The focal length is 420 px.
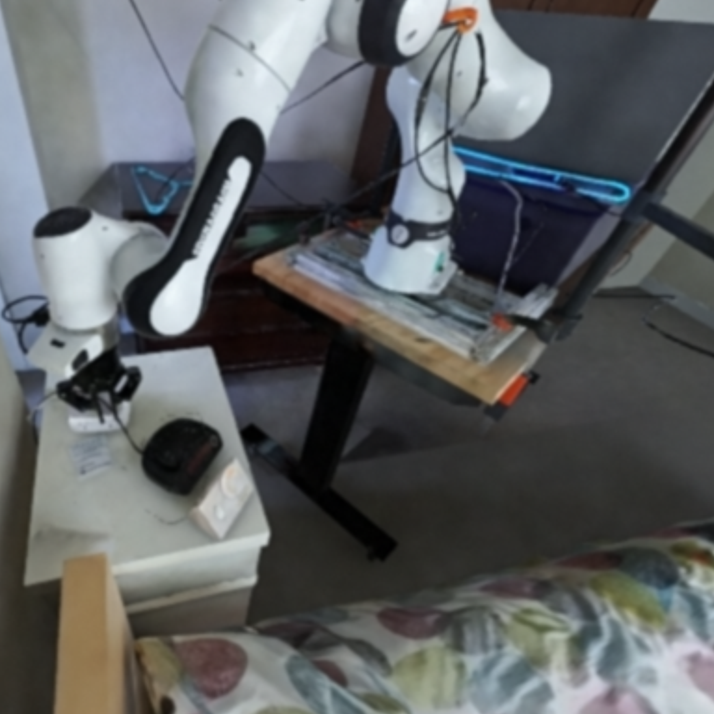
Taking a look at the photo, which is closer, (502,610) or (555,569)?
(502,610)

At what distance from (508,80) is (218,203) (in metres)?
0.497

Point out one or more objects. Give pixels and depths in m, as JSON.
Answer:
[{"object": "black alarm clock", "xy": [173, 458], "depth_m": 0.606}]

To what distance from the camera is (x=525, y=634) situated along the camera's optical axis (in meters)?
0.886

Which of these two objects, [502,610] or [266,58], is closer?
[266,58]

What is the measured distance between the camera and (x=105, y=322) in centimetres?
47.9

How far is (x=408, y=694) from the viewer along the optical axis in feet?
2.418

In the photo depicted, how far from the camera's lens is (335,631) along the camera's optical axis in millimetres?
841

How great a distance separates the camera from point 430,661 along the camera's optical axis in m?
0.808

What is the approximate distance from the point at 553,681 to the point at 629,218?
827 mm

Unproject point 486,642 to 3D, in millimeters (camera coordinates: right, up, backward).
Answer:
(188, -522, -851)

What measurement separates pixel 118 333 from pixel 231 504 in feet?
1.000

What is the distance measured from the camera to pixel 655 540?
121.1 cm

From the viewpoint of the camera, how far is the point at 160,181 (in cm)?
134.5

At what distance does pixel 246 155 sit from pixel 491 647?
0.903 meters

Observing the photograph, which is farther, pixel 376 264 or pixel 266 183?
pixel 266 183

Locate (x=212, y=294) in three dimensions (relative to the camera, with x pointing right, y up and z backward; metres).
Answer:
(-0.567, 0.224, -1.439)

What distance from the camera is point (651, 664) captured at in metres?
0.913
